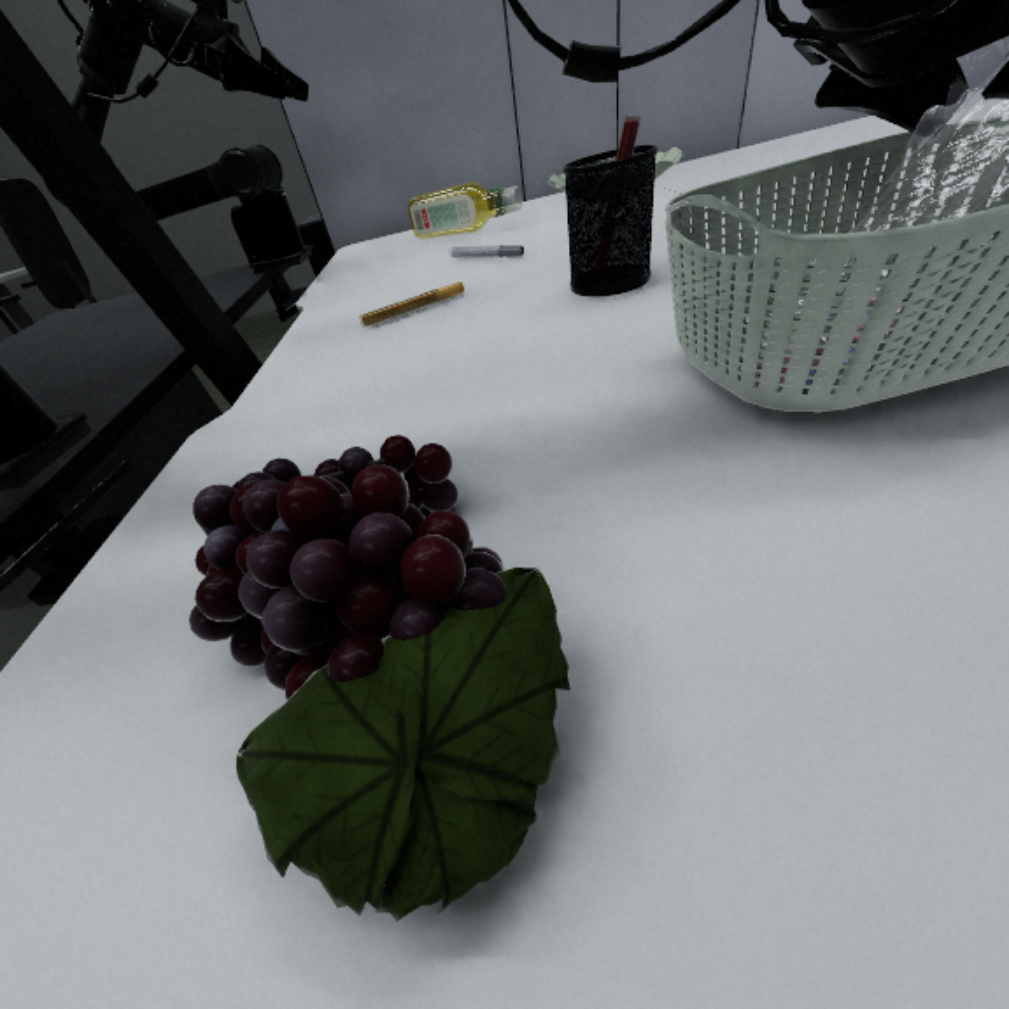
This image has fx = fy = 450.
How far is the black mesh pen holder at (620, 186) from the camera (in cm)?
42.5
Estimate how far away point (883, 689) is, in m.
0.147
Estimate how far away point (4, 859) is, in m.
0.163
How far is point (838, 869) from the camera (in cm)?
11.8
